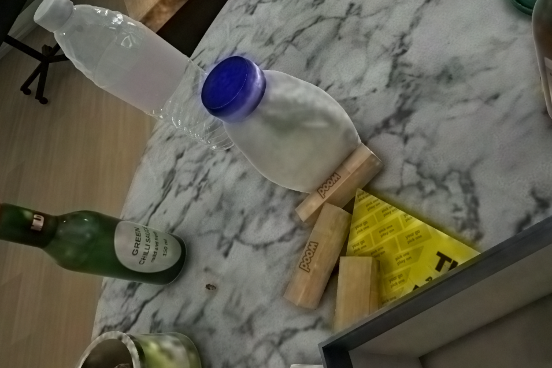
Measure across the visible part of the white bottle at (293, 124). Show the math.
Real size ≈ 7.1 cm
Endpoints: (254, 166), (325, 91)
Size in pixels = √((325 - 254)² + (166 - 91)²) = 103 px
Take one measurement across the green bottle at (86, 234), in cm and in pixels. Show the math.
Real size ≈ 4.8 cm
Endpoints: (80, 272), (91, 210)
Size in pixels = √((91 - 80)² + (272 - 210)²) = 63 px
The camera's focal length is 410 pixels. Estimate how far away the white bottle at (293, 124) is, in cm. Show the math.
Depth = focal length × real size / size in pixels = 410 × 7.1 / 103 = 28.3 cm
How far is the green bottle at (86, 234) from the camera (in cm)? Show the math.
Depth = focal length × real size / size in pixels = 410 × 4.8 / 63 = 31.2 cm
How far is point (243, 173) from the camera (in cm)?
40.6
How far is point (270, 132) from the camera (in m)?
0.26
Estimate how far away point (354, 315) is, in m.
0.27
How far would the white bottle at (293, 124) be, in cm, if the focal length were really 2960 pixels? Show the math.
Depth = focal length × real size / size in pixels = 2960 × 7.1 / 103 = 204.0 cm
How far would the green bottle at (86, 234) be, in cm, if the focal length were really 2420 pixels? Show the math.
Depth = focal length × real size / size in pixels = 2420 × 4.8 / 63 = 184.4 cm
